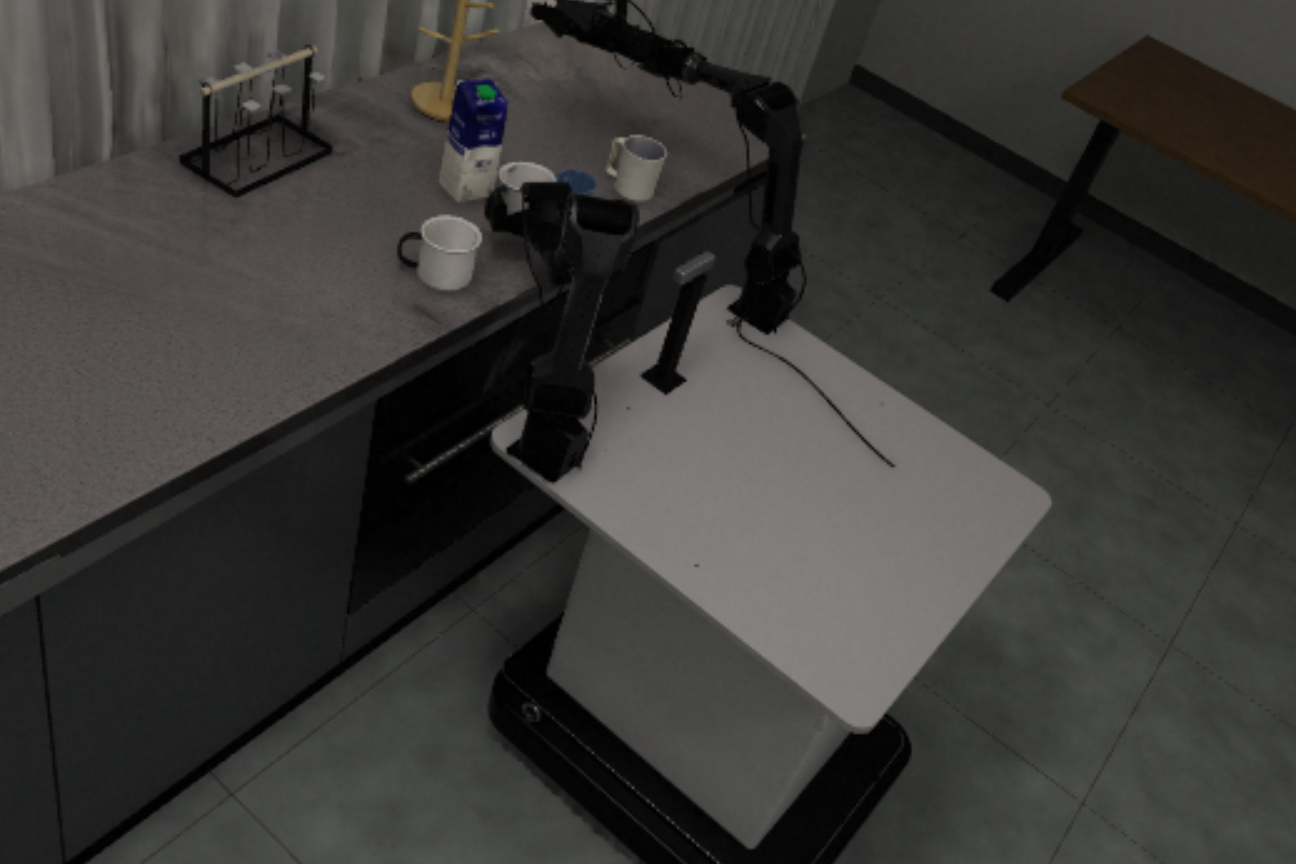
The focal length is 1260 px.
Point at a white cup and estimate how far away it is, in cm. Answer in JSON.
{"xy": [455, 263], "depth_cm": 198.9}
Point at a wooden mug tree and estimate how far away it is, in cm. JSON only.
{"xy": [438, 103], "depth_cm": 242.6}
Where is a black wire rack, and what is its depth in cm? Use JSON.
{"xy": [250, 73], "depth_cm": 203.9}
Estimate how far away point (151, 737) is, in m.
1.962
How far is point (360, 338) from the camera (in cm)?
189.0
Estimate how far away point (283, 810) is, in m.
2.202
